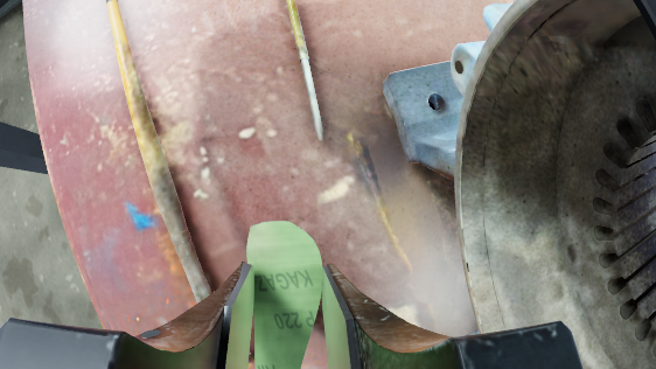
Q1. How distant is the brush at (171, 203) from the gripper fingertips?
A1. 75 mm

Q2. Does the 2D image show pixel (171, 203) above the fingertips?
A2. yes

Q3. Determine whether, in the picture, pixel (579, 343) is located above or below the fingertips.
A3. below

